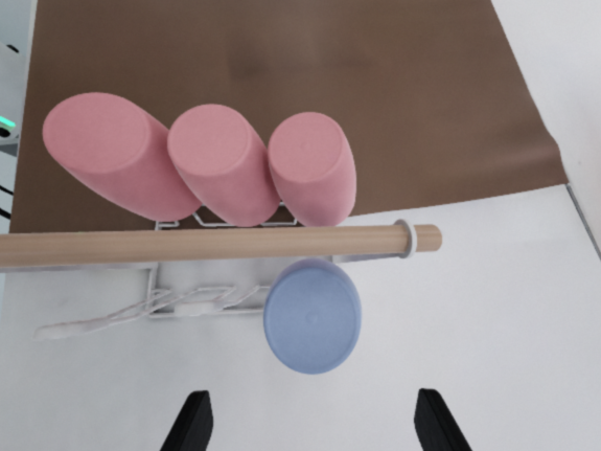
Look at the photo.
- Approach-axis distance from fingertips to the pink cup near (x=147, y=181), please.
- 7.1cm
- State the gripper-frame displacement from the fingertips to the white cup rack near (x=403, y=240).
- right 4.5cm; up 5.6cm; forward 2.5cm
- Sideways adjustment for the pink cup near (x=147, y=181)?
- left 11.2cm
- Which way is point (x=187, y=200) from the gripper, left or right?
- left
- Fingertips: closer than 4cm to the blue cup near (x=313, y=320)? True or false?
- true
- What lateral offset separates point (x=162, y=351) from the gripper's fingertips?
- left 17.1cm
